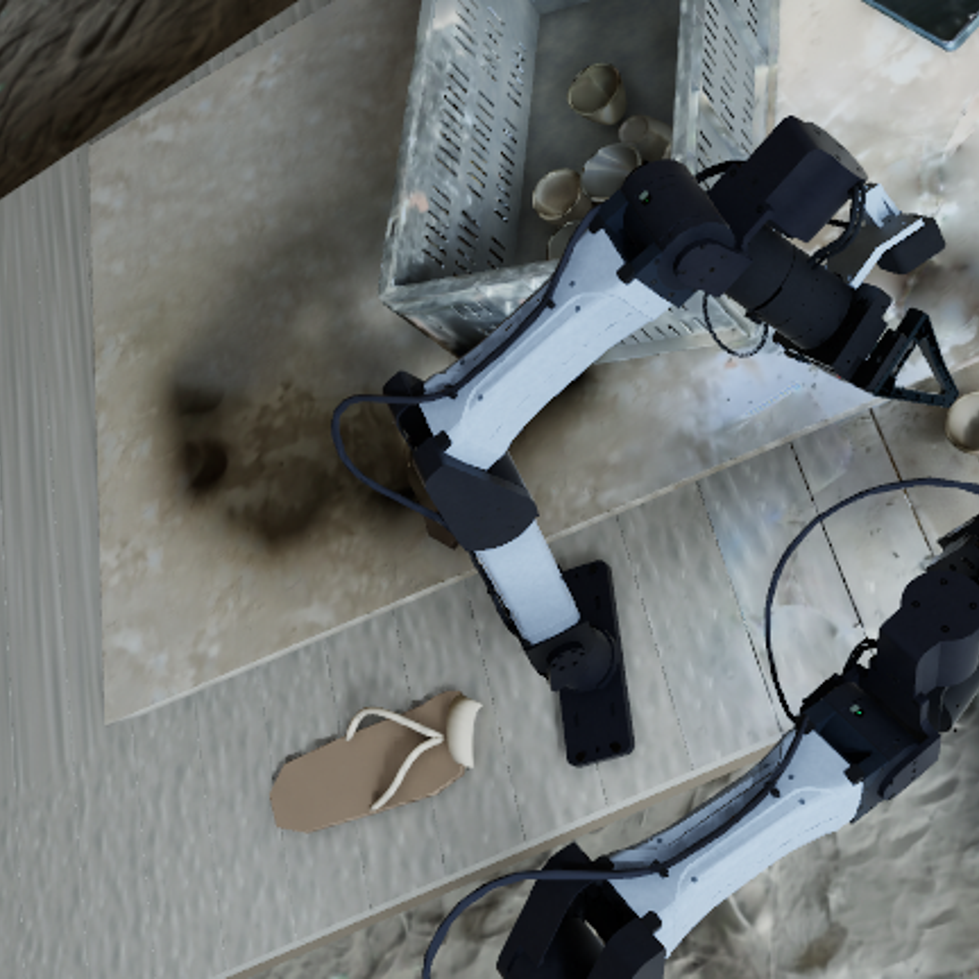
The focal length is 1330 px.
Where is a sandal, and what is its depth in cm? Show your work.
Pixel: (345, 773)
Edge pixels: (362, 708), (391, 808)
Span in the image = √((391 - 362)² + (808 - 708)²) = 104 px
Physical span ≈ 10.7 cm
Depth = focal length × physical span / span in the image = 1330 × 10.7 / 104 = 136.8 cm
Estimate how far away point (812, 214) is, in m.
0.888
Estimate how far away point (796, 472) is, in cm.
130.0
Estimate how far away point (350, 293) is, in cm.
162.8
